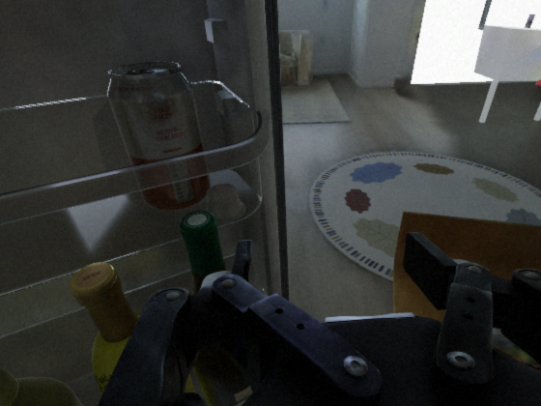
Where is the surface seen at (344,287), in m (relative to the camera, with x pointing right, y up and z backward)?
(0.327, -0.372, -1.339)

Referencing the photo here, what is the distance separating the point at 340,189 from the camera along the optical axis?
6.576ft

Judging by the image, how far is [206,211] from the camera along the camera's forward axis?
0.820 feet

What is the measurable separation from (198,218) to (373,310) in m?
1.175

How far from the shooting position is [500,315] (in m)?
0.111

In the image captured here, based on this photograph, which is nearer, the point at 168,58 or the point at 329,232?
the point at 168,58

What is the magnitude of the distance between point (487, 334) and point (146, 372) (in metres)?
0.087

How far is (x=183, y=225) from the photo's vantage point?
0.236m

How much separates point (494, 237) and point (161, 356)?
0.649m

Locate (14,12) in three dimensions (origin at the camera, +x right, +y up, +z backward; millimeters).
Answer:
(-193, 144, -247)

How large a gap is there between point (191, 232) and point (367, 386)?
18.4 centimetres

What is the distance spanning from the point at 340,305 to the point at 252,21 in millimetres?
1210

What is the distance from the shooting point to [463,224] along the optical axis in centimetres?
55.8

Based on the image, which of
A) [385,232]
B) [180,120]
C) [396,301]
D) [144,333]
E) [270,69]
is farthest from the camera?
[385,232]

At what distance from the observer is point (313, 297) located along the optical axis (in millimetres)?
1307

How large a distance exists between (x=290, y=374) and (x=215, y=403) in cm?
31.5

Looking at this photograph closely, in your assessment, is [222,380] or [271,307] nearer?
[271,307]

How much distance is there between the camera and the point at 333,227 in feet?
5.514

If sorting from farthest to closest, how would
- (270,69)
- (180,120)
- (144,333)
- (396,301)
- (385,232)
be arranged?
1. (385,232)
2. (396,301)
3. (270,69)
4. (180,120)
5. (144,333)

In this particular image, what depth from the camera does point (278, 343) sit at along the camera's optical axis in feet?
0.272

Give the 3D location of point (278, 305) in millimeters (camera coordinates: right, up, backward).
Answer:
(3, -31, -93)

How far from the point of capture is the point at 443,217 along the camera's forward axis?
0.565m
